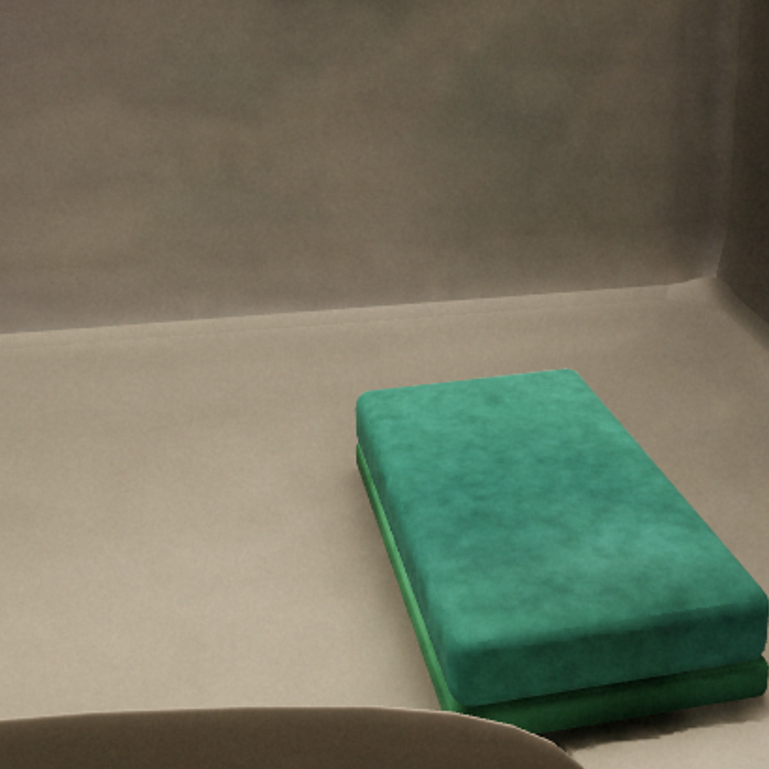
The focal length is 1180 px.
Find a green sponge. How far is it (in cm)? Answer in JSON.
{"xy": [584, 526], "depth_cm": 22.6}
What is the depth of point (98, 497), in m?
0.287
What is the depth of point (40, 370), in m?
0.362
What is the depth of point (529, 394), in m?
0.283
